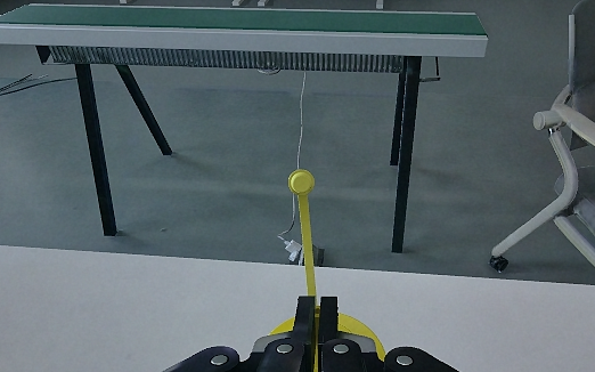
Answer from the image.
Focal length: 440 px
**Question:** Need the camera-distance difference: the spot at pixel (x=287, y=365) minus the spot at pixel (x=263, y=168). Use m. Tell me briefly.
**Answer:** Looks like -1.896 m.

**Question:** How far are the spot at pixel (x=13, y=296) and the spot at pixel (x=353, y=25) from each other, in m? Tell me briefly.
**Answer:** About 1.155 m, straight-line.

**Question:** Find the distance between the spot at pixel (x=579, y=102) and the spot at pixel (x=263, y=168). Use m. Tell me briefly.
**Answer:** Estimated: 1.307 m.

